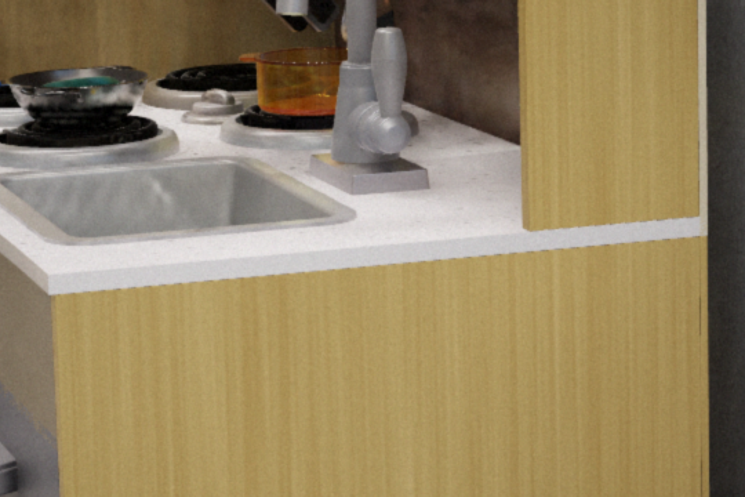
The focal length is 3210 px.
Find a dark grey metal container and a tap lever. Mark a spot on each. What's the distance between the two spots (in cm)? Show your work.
Dark grey metal container: pixel (86, 112), depth ≈ 210.5 cm
Tap lever: pixel (392, 98), depth ≈ 193.7 cm
Offset across the image ≈ 19.7 cm
Depth offset = 210.5 - 193.7 = 16.8 cm
Distance = sqrt(offset across the image^2 + depth offset^2) = sqrt(19.7^2 + 16.8^2) = 25.9 cm
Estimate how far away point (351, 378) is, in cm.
180.0
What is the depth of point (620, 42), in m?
1.815
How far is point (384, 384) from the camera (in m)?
1.807
